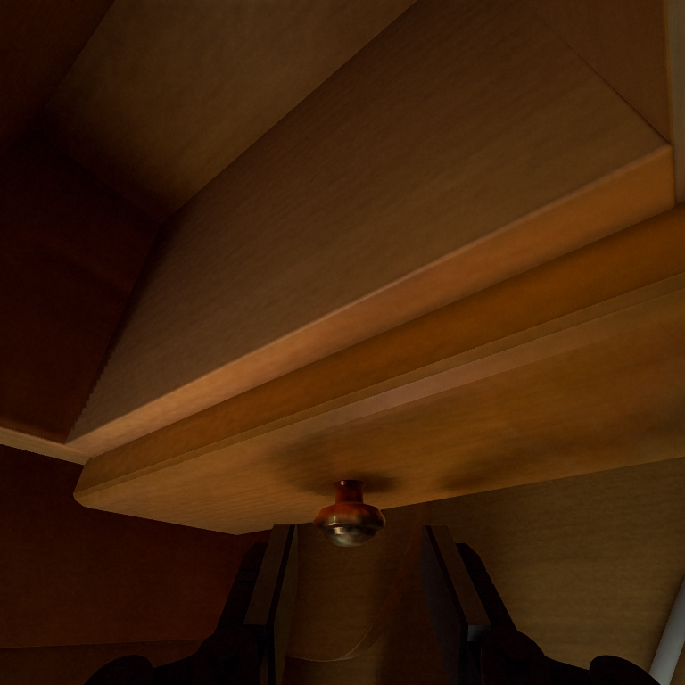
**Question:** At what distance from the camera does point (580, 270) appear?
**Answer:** roughly 0.067 m

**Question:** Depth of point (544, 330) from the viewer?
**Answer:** roughly 0.067 m

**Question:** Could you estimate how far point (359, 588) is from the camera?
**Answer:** roughly 0.286 m

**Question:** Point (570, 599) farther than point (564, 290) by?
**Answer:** roughly 0.159 m

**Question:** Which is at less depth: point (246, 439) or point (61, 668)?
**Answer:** point (246, 439)

